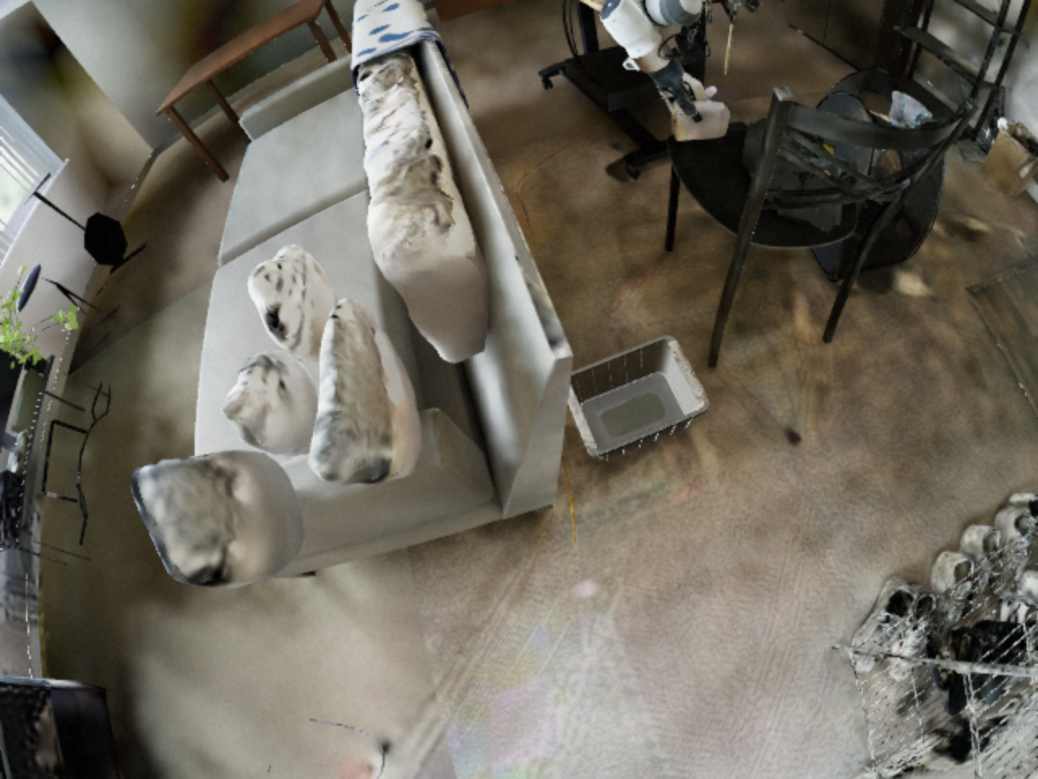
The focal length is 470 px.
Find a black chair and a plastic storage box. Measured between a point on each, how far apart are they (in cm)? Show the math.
Black chair: pixel (719, 193), depth ≈ 97.1 cm
Plastic storage box: pixel (604, 411), depth ≈ 131.8 cm
Gap in the image plane ≈ 57.5 cm
Depth gap = 131.8 - 97.1 = 34.7 cm
Distance = √(gap in the image plane² + depth gap²) = √(57.5² + 34.7²) = 67.2 cm
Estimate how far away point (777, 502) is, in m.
1.099
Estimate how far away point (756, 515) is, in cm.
110.0
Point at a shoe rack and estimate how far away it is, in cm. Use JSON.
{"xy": [943, 664], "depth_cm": 44.6}
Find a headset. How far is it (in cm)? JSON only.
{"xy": [712, 117], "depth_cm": 92.1}
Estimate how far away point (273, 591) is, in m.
1.294
